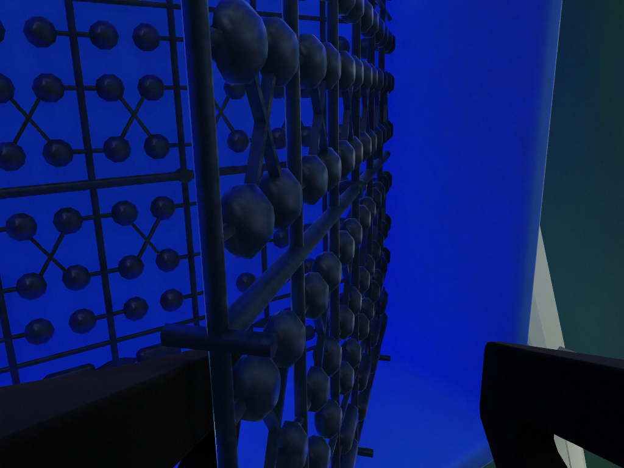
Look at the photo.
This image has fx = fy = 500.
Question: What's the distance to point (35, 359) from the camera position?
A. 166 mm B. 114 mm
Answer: A

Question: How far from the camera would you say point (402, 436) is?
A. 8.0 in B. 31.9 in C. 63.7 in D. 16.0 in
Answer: A

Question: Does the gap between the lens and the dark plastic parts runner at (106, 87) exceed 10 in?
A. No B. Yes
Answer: A

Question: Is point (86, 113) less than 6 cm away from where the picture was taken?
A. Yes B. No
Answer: B

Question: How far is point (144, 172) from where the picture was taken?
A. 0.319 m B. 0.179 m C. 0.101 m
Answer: B

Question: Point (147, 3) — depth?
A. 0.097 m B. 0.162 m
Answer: B

